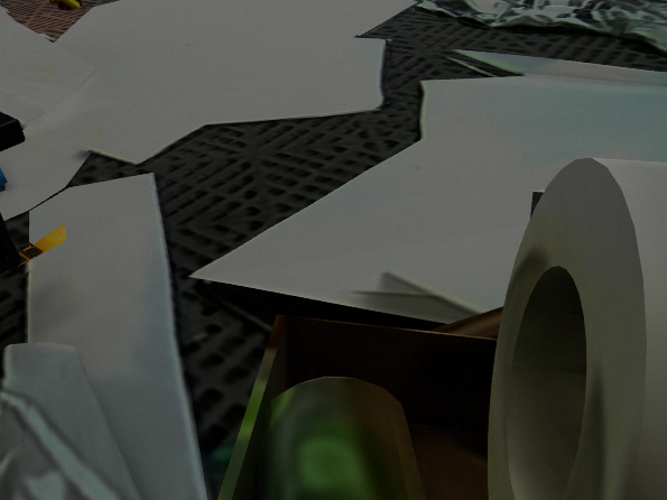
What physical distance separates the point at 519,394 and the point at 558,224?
7.0 cm

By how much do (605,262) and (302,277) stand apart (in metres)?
0.41

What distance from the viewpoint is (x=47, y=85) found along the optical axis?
3.858ft

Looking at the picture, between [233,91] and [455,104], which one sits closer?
[455,104]

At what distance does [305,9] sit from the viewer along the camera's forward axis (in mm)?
1641

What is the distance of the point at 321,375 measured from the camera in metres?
0.33

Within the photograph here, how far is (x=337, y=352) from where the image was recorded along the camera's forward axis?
0.32 metres

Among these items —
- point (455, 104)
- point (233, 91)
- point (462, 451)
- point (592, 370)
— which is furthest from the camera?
point (233, 91)

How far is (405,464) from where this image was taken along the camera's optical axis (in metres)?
0.24

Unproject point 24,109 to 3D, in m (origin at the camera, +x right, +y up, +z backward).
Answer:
(-0.582, 0.265, -1.073)

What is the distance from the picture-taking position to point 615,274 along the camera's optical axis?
5.86 inches

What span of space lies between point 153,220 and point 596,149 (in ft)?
1.85

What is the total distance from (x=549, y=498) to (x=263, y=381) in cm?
12.5

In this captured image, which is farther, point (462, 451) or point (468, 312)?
point (468, 312)

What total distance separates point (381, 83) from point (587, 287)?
1051mm

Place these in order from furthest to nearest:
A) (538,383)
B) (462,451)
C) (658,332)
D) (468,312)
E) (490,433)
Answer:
(468,312) > (462,451) > (490,433) > (538,383) > (658,332)

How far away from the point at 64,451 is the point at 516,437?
0.34m

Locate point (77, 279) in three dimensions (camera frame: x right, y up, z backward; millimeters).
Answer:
(-301, -35, -665)

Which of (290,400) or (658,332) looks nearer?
(658,332)

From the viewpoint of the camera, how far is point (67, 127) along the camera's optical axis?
41.01 inches

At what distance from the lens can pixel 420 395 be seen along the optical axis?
12.87 inches

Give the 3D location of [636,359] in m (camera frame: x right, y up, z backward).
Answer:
(0.062, -0.023, -0.131)

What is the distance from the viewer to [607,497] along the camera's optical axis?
5.28 inches
